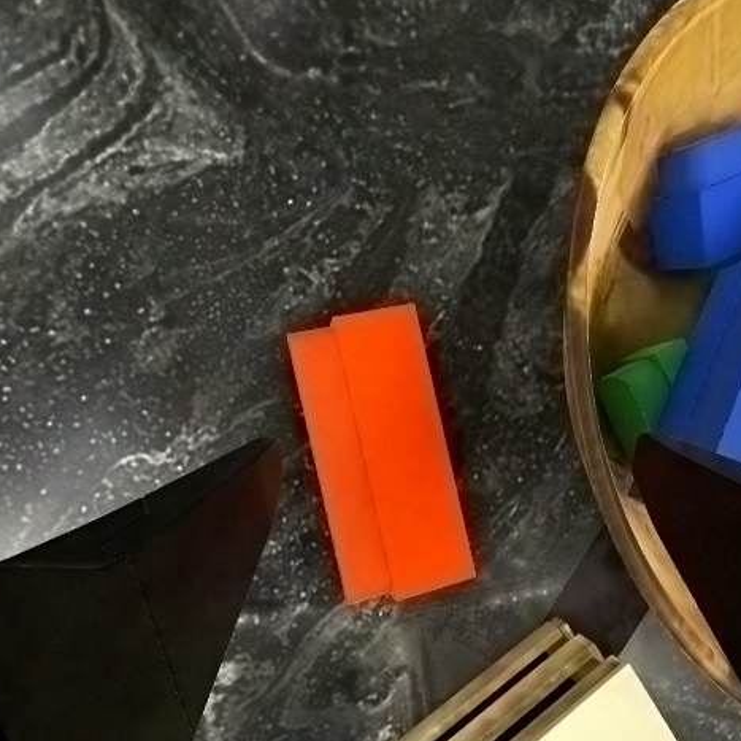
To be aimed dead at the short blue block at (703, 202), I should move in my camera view up.
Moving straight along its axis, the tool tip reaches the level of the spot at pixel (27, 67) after one hundred seventy millimetres.
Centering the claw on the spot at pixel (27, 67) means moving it one hundred eighty-six millimetres to the left and one hundred five millimetres up.
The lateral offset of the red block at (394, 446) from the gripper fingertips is eighteen millimetres to the left.
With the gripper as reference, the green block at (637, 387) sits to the right.
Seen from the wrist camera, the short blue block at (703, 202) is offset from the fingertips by one hundred thirty-four millimetres to the right.
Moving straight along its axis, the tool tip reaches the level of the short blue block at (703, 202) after one hundred sixty-six millimetres.
